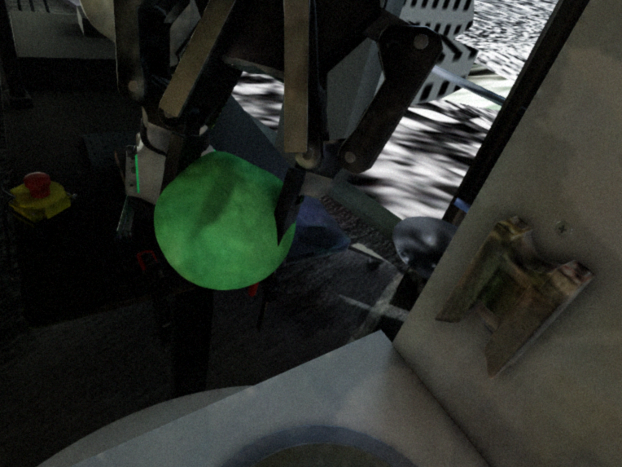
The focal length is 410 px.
Operator: the depth at point (425, 315)? Use inches. Number only.
Robot: 11.1
Operator: How far apart are the green toy at (228, 226) and the stop button at (52, 203) in real space, point to point? Use inches. Number only.
Robot: 27.0
Operator: Let me know the depth of the stop button at (52, 203). Use inches. Number only.
Robot: 28.1
Operator: What's the depth to the green toy at (228, 226)? Use inches. Number only.
Robot: 6.6
Operator: What distance is point (48, 311) from the camera at? Use inches. Number only.
Robot: 24.4
Operator: What's the distance to point (19, 226) from the camera position? Use inches. Number only.
Robot: 28.8
Operator: So how far away from us is point (269, 71) in this picture? Use inches. Number only.
Robot: 6.7
